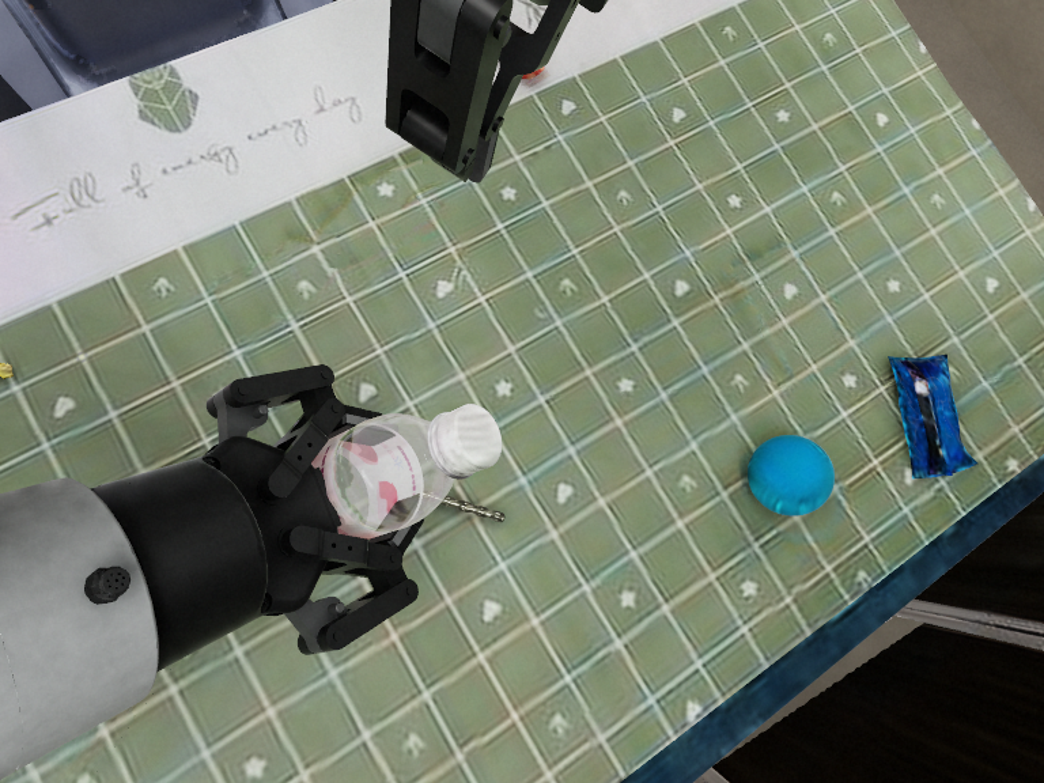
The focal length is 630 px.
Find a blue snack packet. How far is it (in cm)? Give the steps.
Pixel: (931, 378)
Opposite edges: (921, 357), (945, 475)
Size in the image = √((945 − 921)² + (475 − 357)²) = 120 px
Physical size ≈ 10.9 cm
Depth = focal length × physical size ÷ size in the image = 630 × 10.9 ÷ 120 = 57.2 cm
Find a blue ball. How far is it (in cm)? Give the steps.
Pixel: (778, 472)
Opposite edges: (791, 435), (791, 516)
Size in the image = 516 − 435 = 81 px
Physical size ≈ 6.5 cm
Depth = focal length × physical size ÷ size in the image = 630 × 6.5 ÷ 81 = 50.6 cm
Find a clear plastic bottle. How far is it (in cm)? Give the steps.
Pixel: (381, 494)
Opposite edges: (372, 418), (413, 523)
Size in the image = √((413 − 372)² + (523 − 418)²) = 113 px
Physical size ≈ 5.6 cm
Depth = focal length × physical size ÷ size in the image = 630 × 5.6 ÷ 113 = 31.2 cm
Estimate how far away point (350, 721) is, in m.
0.458
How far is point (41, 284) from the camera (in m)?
0.479
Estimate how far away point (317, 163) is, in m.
0.534
